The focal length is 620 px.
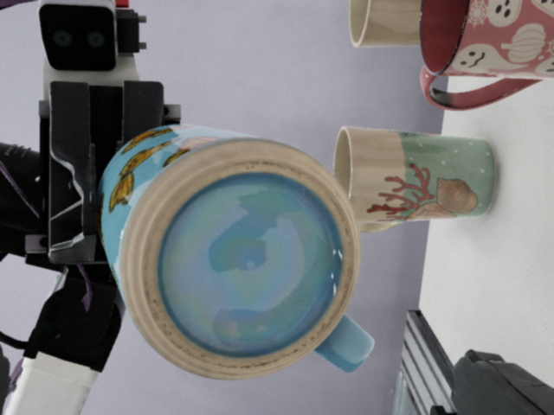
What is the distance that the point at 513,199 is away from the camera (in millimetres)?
532

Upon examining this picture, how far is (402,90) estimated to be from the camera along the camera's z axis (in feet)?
2.424

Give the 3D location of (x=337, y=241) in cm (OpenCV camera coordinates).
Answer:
(2.1, 1.2, 21.5)

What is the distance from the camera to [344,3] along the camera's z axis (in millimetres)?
701

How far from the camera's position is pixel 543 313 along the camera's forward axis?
47.9cm

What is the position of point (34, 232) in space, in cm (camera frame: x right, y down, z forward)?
(-16.7, 1.7, 42.4)

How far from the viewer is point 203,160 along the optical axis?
19.5cm

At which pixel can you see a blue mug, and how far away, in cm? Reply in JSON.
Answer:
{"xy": [202, 207], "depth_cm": 19.8}

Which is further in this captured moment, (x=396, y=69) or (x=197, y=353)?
(x=396, y=69)

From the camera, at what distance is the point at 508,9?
33.6cm

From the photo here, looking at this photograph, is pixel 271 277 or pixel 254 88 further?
pixel 254 88

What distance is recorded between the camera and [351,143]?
0.550m

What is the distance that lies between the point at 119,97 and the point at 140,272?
0.633 ft

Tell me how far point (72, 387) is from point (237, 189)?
0.333 metres

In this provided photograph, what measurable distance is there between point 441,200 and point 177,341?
40.8cm

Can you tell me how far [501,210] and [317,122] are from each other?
267 mm

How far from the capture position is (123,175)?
0.787 feet

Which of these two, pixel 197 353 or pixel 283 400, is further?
pixel 283 400
